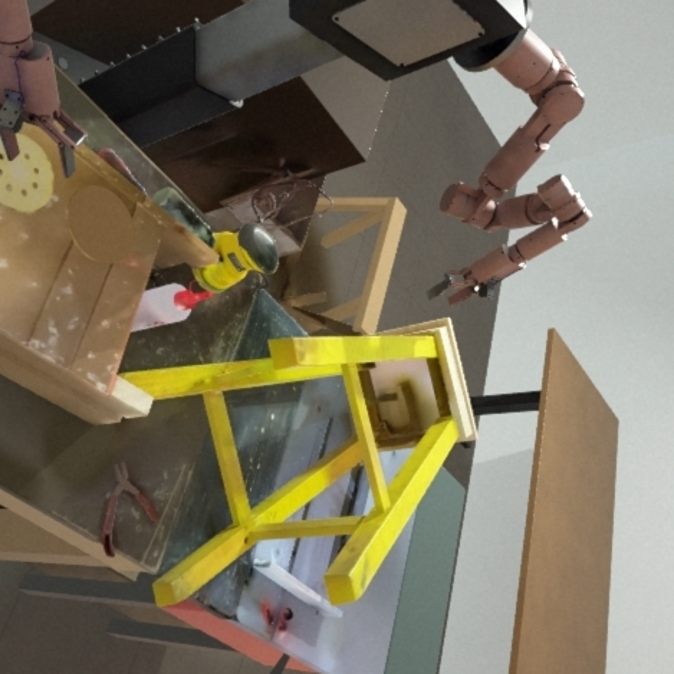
From the viewpoint of this photo, the red-handled pliers at 151,506 is 1.4 m away.
The z-distance from the camera to the yellow wooden stool at 398,407 is 1.9 m.
In this image, the depth of the trestle at 384,259 is roughly 2.9 m.
Straight-line distance, the white glue bottle at 151,301 to the long flat strip at 299,591: 0.7 m.
Of the long flat strip at 299,591 and the yellow sanding disc at 12,176, the one sitting further away is the long flat strip.
